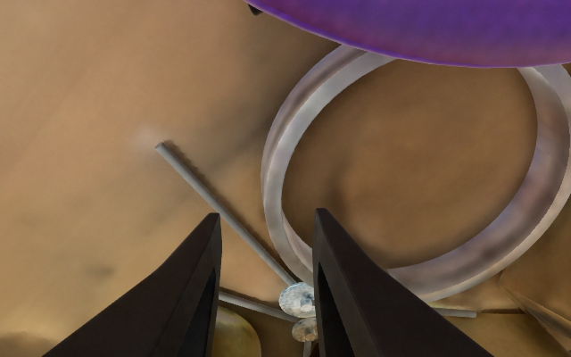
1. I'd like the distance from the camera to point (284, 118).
around 10.7 cm
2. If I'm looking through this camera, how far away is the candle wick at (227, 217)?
around 12.9 cm
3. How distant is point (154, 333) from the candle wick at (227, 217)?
around 7.0 cm
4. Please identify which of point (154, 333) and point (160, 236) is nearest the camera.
point (154, 333)
